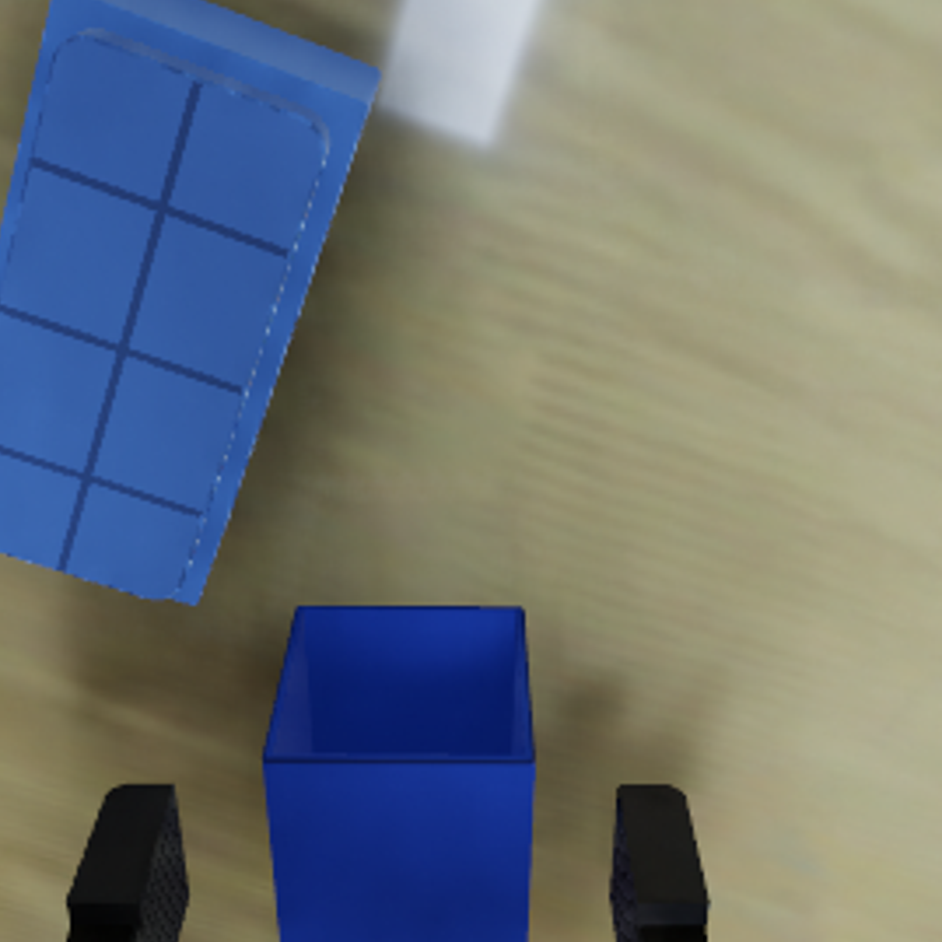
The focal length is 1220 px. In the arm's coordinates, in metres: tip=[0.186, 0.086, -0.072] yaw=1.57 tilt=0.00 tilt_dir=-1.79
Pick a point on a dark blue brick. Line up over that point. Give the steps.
Dark blue brick: at (397, 733)
Spot straight below the gripper: (397, 845)
Error right in the image ≈ -0.002 m
Error up in the image ≈ -0.008 m (measured in the arm's xy plane; from this camera angle, the point appears above the landing spot)
Image right, in the arm's axes = (cos(yaw), sin(yaw)) = (cos(1.57), sin(1.57)) = (0.001, 1.000)
Image up, in the arm's axes = (-sin(yaw), cos(yaw)) = (-1.000, 0.001)
Move = error right × image right + error up × image up = -0.002 × (0.001, 1.000) + (-0.008) × (-1.000, 0.001) = (0.008, -0.002) m
Goal = tip + move = (0.186, 0.086) + (0.008, -0.002) = (0.194, 0.084) m
Length of the move = √(0.008² + (-0.002)²) = 0.008 m
Lined up already (within 0.02 m)? 0.008 < 0.02, so yes
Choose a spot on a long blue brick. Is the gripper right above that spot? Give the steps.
Long blue brick: at (145, 152)
Spot straight below the gripper: (397, 845)
Error right in the image ≈ -0.023 m
Error up in the image ≈ 0.081 m
Image right, in the arm's axes = (cos(yaw), sin(yaw)) = (cos(1.57), sin(1.57)) = (0.001, 1.000)
Image up, in the arm's axes = (-sin(yaw), cos(yaw)) = (-1.000, 0.001)
Move = error right × image right + error up × image up = -0.023 × (0.001, 1.000) + 0.081 × (-1.000, 0.001) = (-0.081, -0.023) m
Goal = tip + move = (0.186, 0.086) + (-0.081, -0.023) = (0.105, 0.063) m
Length of the move = √((-0.081)² + (-0.023)²) = 0.084 m
Lined up (within 0.02 m)? 0.084 ≥ 0.02, so no
